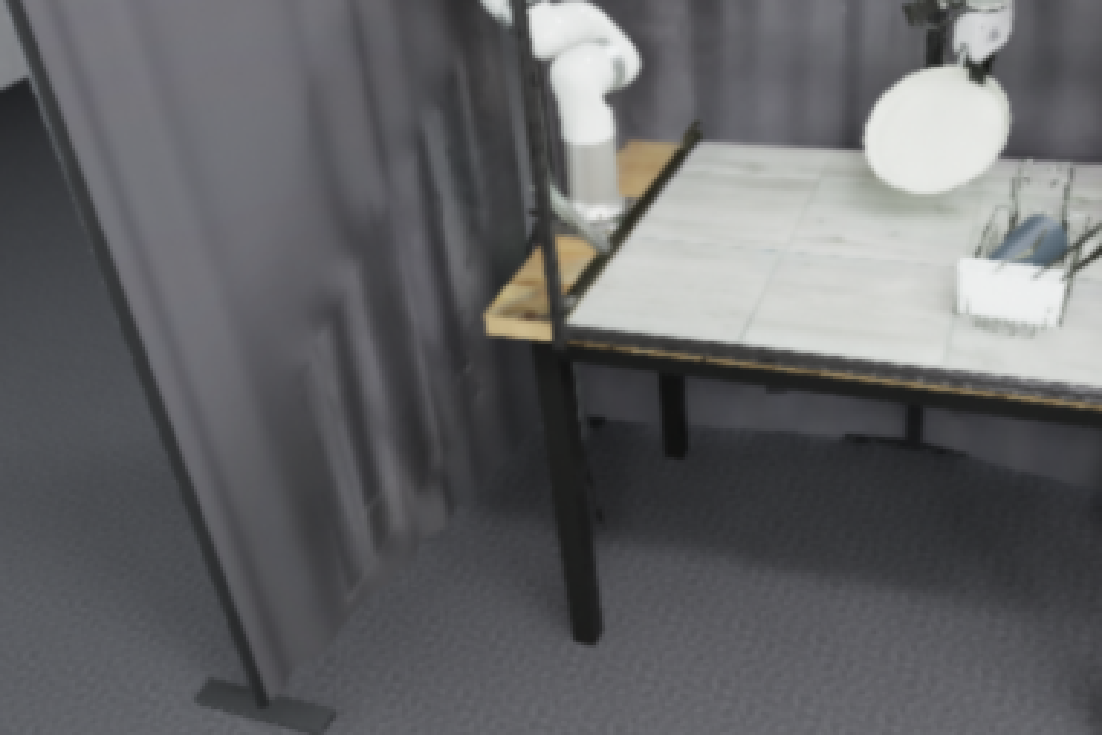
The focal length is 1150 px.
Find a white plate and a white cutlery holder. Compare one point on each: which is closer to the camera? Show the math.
White plate: pixel (955, 140), depth ≈ 201.4 cm
White cutlery holder: pixel (1042, 293), depth ≈ 171.4 cm
Compare the depths: 171.4 < 201.4
Closer: white cutlery holder
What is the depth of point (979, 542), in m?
2.523
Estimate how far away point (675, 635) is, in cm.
236.8
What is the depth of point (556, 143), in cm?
262.2
